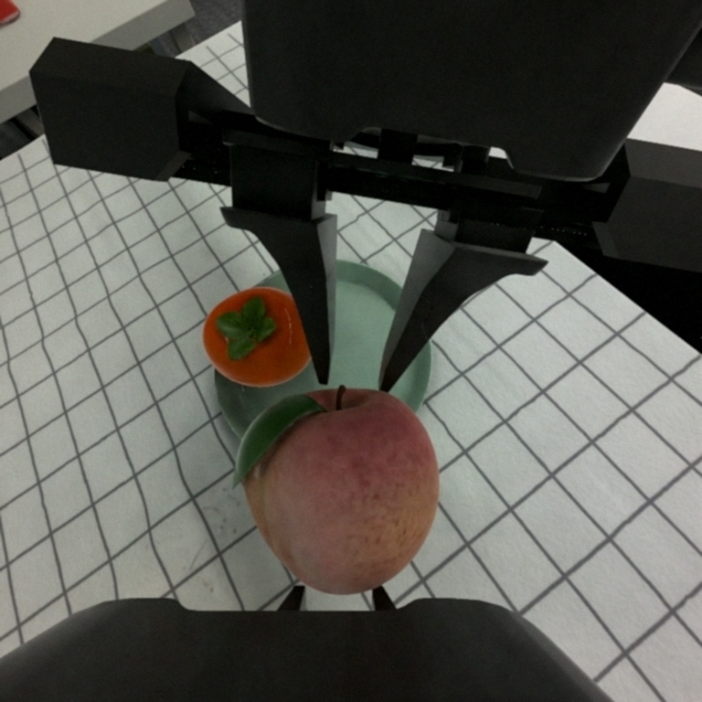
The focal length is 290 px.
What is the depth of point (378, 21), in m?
0.027
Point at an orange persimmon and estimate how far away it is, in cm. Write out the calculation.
Position in the image: (254, 332)
Edge pixels: (239, 291), (268, 386)
Size in pixels = √((268 − 239)² + (386 − 291)²) = 99 px
Actual size ≈ 7.8 cm
Distance from the camera = focal length × actual size / size in pixels = 290 × 7.8 / 99 = 22.8 cm
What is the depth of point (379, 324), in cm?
26.4
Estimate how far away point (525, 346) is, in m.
0.245
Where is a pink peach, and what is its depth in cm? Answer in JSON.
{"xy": [362, 515], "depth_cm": 8.6}
